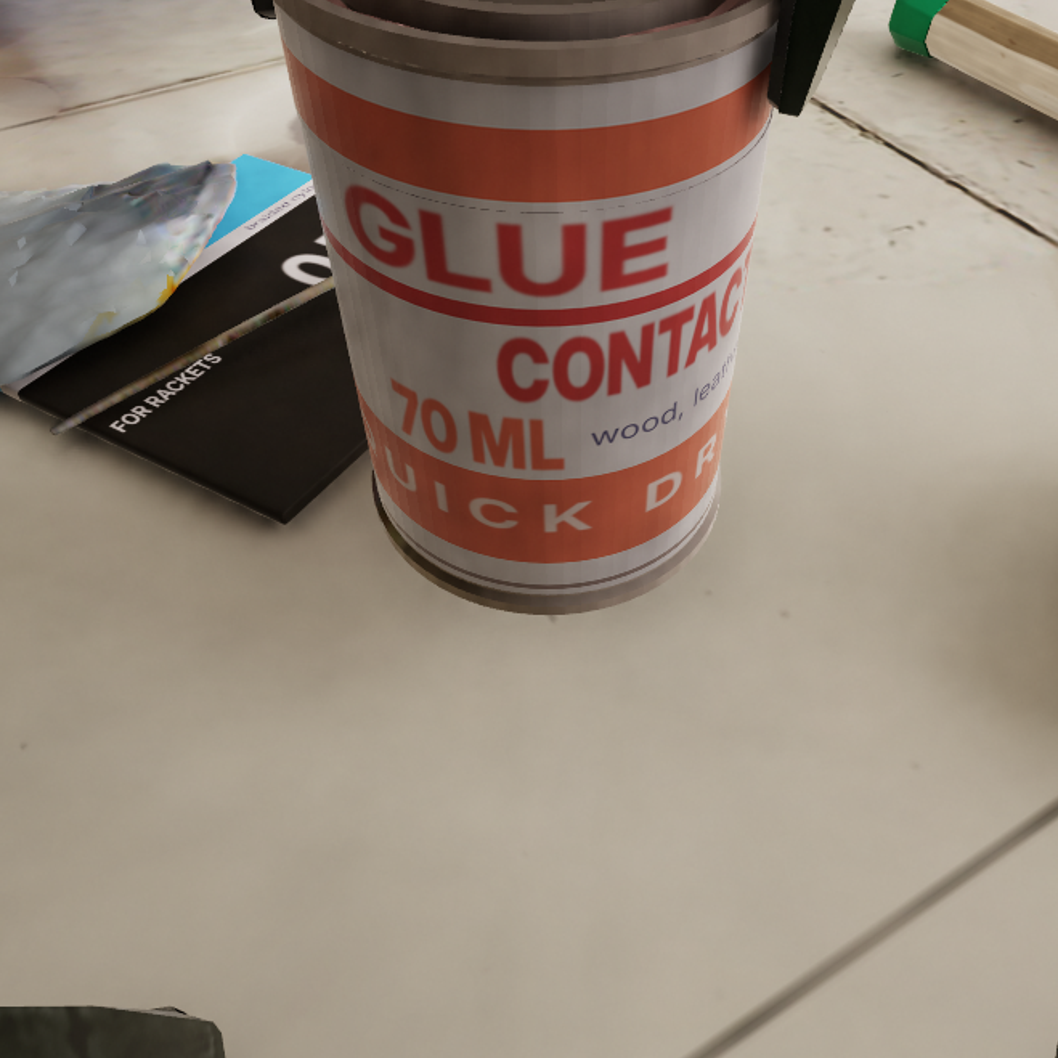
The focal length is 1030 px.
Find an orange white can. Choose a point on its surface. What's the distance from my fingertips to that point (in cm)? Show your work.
Where the fingertips would meet: at (629, 1003), depth ≈ 10.4 cm
Orange white can: at (622, 360), depth ≈ 14.5 cm
Ahead = object depth − fingertip depth = 14.5 − 10.4 = 4.1 cm
Right of the fingertips ≈ 0.0 cm
Down from the fingertips ≈ -7.2 cm
Straight-line distance = √(ahead² + right² + down²) = √(4.1² + 0.0² + (-7.2)²) = 8.3 cm
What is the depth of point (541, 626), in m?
0.223
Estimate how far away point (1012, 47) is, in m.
0.381
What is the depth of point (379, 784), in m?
0.198
